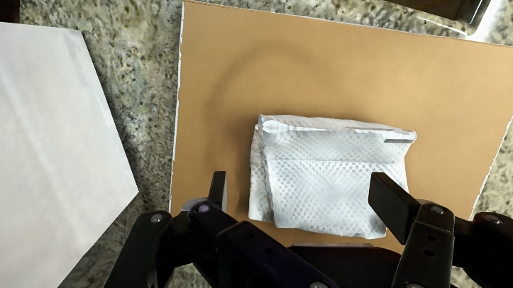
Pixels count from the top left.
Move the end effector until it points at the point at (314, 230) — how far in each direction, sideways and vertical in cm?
right by 5.4 centimetres, then down by 13.2 centimetres

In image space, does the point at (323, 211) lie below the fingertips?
yes

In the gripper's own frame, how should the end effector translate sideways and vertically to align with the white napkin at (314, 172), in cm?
right by 5.0 centimetres, then down by 5.7 centimetres

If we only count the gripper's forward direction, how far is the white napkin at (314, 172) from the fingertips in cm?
12.6 centimetres

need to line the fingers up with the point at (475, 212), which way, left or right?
right

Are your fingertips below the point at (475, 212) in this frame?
no

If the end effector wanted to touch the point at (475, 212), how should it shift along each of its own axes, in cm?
right by 31.4 centimetres, then down by 15.2 centimetres, then forward by 18.8 centimetres

